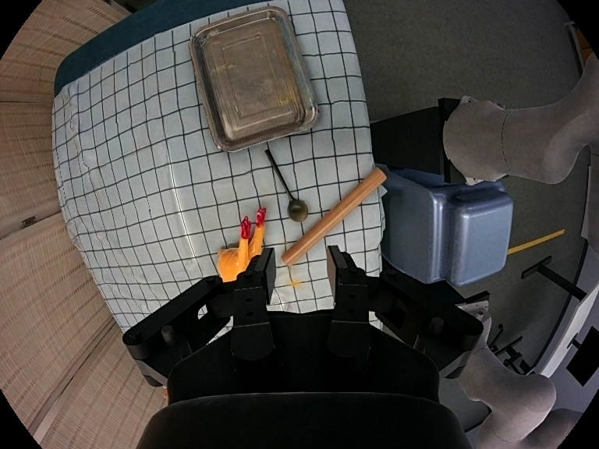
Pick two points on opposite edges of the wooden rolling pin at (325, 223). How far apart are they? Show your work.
Actual span ≈ 23.6 cm
Edges: (284, 263), (382, 171)
Span in the image = √((382 − 284)² + (263 − 171)²) = 134 px
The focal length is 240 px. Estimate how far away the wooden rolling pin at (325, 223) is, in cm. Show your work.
Depth = focal length × actual span ÷ span in the image = 240 × 23.6 ÷ 134 = 42.3 cm
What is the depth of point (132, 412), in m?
0.489
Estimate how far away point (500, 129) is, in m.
0.239
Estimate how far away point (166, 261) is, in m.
0.433
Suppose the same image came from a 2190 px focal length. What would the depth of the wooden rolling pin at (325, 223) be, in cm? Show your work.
Depth = focal length × actual span ÷ span in the image = 2190 × 23.6 ÷ 134 = 385.7 cm
